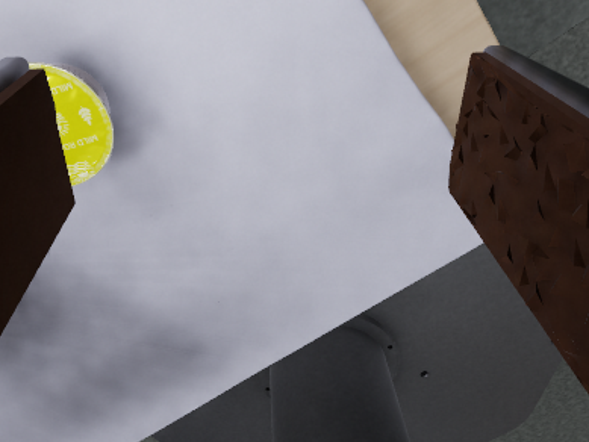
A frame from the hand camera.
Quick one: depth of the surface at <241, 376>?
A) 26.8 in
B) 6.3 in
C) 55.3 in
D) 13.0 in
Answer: D) 13.0 in
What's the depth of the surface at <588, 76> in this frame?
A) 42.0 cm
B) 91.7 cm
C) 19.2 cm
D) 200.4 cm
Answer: B) 91.7 cm
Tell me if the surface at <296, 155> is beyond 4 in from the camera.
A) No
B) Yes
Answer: B) Yes
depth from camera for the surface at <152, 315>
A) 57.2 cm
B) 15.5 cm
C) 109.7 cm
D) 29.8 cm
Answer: D) 29.8 cm
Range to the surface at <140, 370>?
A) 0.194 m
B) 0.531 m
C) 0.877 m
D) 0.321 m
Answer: D) 0.321 m
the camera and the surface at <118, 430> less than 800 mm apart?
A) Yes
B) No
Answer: A) Yes
